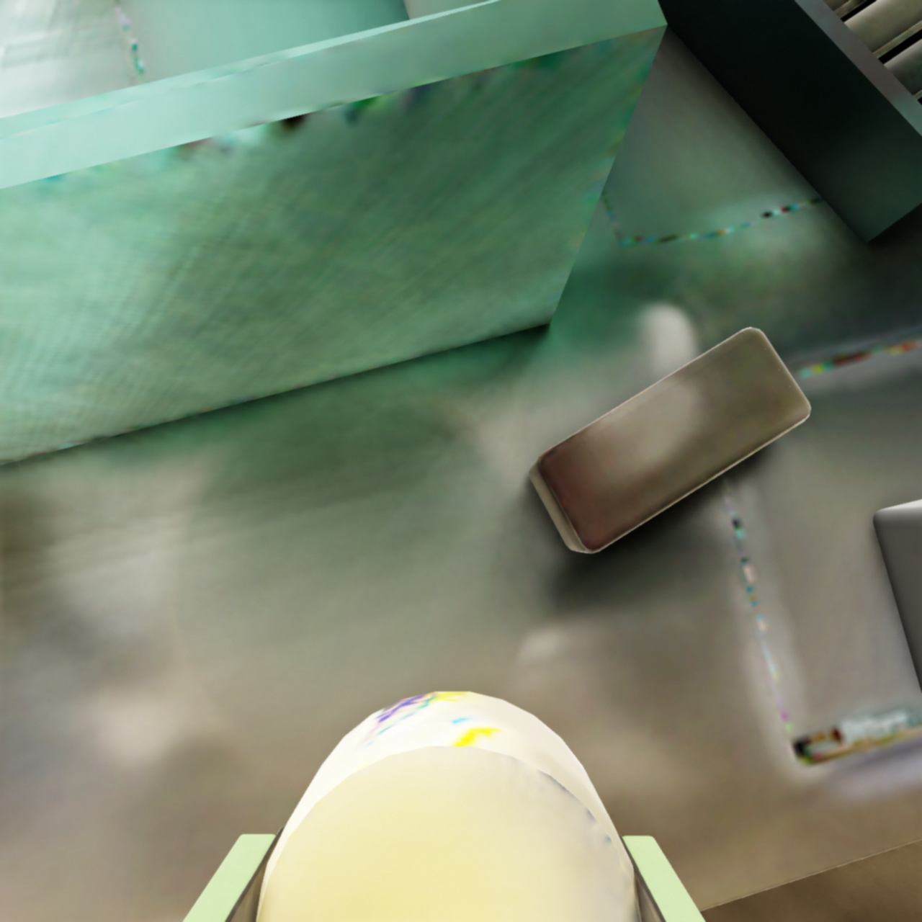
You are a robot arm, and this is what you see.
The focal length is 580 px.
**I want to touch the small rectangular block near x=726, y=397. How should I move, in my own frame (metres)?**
right by 0.082 metres, up by 0.109 metres and forward by 0.045 metres

